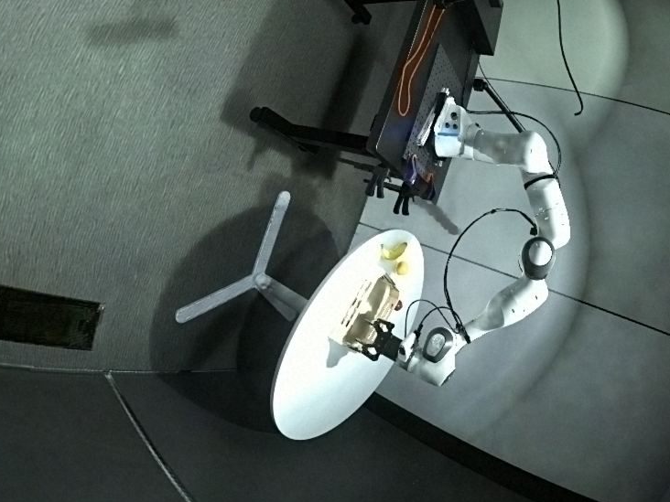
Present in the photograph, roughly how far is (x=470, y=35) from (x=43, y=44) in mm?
1665

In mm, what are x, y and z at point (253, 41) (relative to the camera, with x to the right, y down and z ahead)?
(-349, -942, 1361)

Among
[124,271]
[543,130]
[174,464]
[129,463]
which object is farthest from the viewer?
[543,130]

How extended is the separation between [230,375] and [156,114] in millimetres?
1460

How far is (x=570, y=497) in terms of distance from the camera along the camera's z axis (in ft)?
4.47

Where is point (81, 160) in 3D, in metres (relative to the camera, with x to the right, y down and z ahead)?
(-0.899, -0.309, 0.994)

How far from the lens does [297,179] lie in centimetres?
187.7

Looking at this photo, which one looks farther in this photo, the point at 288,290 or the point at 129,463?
the point at 288,290

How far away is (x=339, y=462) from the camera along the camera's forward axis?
146.9 centimetres

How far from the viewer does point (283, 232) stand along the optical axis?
1934mm

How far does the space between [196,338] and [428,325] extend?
52.52 inches

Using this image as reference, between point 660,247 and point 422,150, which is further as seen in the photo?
point 660,247

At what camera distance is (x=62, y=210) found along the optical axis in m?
1.00

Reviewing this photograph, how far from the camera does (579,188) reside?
1669mm

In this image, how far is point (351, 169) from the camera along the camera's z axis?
7.291 ft

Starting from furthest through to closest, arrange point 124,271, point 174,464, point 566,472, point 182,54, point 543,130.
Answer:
point 543,130 → point 566,472 → point 124,271 → point 182,54 → point 174,464

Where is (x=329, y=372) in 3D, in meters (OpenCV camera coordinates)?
(-0.013, 0.474, 1.323)

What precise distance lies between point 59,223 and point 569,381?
8.126ft

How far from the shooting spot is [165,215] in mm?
1348

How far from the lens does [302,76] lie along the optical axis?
165.0 cm

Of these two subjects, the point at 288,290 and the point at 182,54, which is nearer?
the point at 182,54

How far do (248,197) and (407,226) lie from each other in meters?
1.08

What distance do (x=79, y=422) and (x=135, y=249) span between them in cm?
74.4
